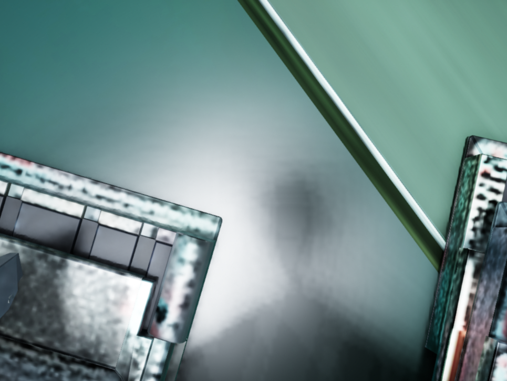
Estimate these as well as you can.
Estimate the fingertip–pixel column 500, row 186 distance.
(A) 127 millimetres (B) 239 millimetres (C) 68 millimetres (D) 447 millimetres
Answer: (C)
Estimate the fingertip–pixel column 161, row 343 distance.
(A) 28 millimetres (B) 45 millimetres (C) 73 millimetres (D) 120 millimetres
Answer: (B)
